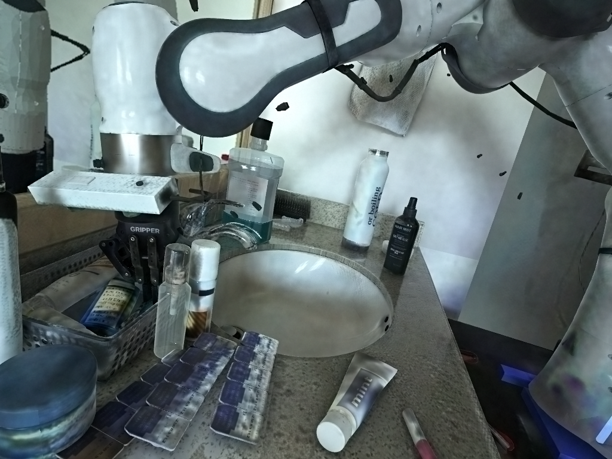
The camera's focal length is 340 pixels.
**Could you figure out which of the spot at pixel 206,39 and the small clear bottle at 174,330 is farther away?**
It would be the small clear bottle at 174,330.

**Quick one: depth of the black spray bottle at 401,256? Report lengths in centimetres.**
Around 74.8 cm.

**The blue white pack at 245,410 — depth? Report lengths in centimetres.**
About 32.1 cm from the camera.

**From this vantage point, how far off is the spot at pixel 117,131? Report lengths in centimetres.**
Approximately 36.3 cm.

